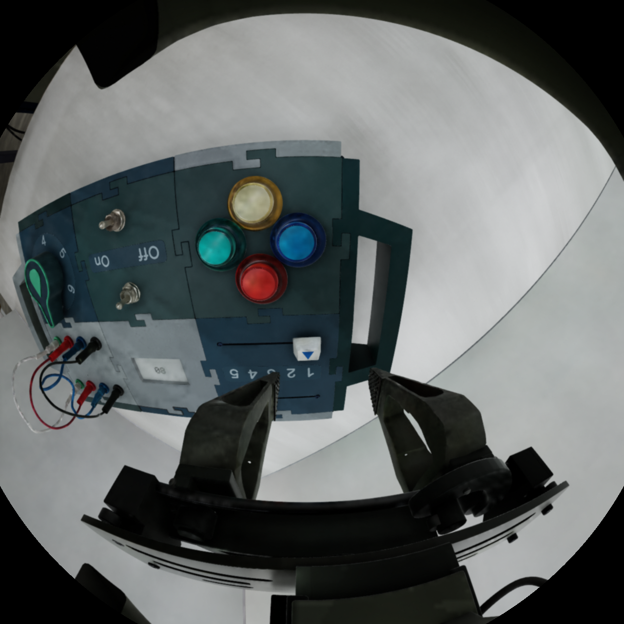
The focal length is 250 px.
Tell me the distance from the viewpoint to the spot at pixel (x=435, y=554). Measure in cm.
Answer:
approximately 2.4 cm
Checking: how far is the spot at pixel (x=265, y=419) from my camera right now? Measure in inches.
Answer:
approximately 4.6 in
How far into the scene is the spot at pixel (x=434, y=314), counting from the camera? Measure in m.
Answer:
approximately 0.278 m
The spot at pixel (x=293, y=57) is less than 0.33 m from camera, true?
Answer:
yes
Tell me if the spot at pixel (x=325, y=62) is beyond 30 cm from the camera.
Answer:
no
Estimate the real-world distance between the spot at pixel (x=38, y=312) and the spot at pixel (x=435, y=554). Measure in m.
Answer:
approximately 0.333 m
